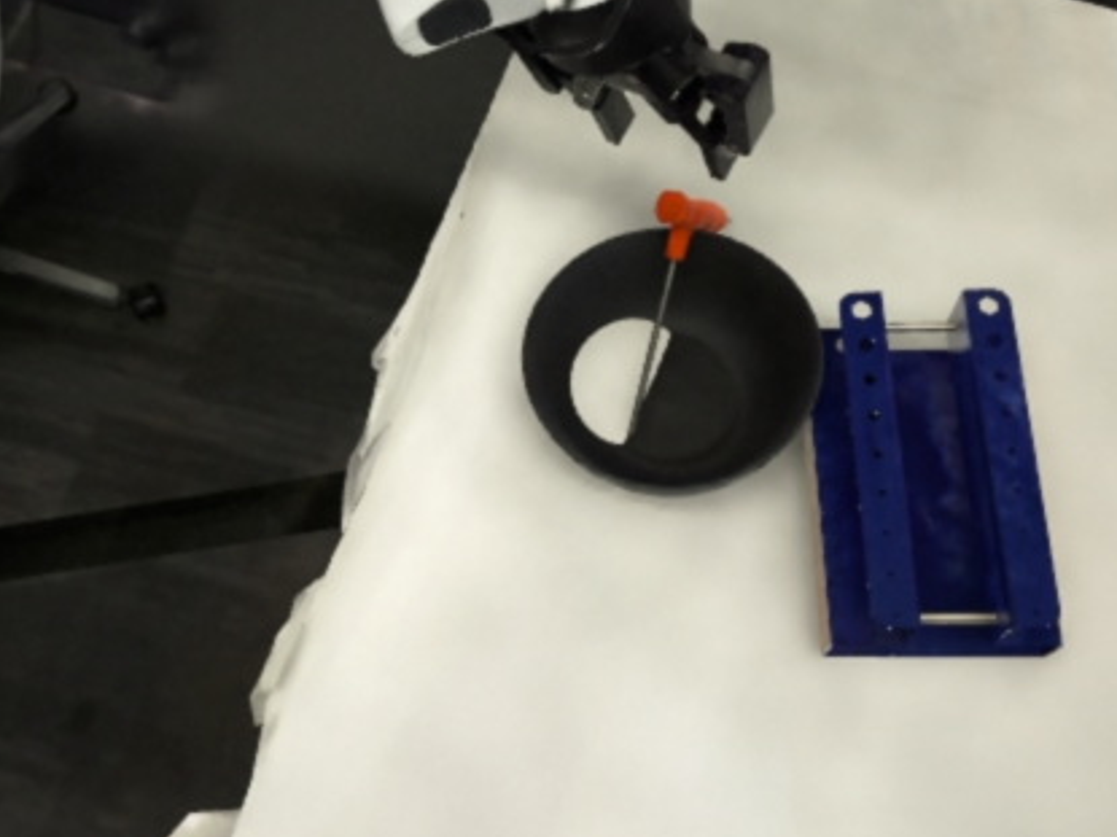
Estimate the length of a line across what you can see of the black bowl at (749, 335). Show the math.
True size ≈ 16.8 cm
Edge pixels: (573, 261), (772, 460)
Size in pixels = √((772 − 573)² + (460 − 261)²) = 281 px
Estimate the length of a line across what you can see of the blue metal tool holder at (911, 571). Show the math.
True size ≈ 12.4 cm
Edge pixels: (808, 485), (1038, 466)
Size in pixels = √((1038 − 808)² + (485 − 466)²) = 231 px
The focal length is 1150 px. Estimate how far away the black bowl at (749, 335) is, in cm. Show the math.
Depth = focal length × true size / size in pixels = 1150 × 16.8 / 281 = 68.8 cm
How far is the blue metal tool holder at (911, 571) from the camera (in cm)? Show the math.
Depth = focal length × true size / size in pixels = 1150 × 12.4 / 231 = 61.7 cm
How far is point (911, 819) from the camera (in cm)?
61.4
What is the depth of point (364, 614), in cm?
67.9
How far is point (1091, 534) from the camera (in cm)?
66.5
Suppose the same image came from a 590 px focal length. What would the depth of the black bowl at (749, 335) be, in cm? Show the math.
Depth = focal length × true size / size in pixels = 590 × 16.8 / 281 = 35.3 cm
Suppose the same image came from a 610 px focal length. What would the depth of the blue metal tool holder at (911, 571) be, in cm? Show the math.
Depth = focal length × true size / size in pixels = 610 × 12.4 / 231 = 32.7 cm
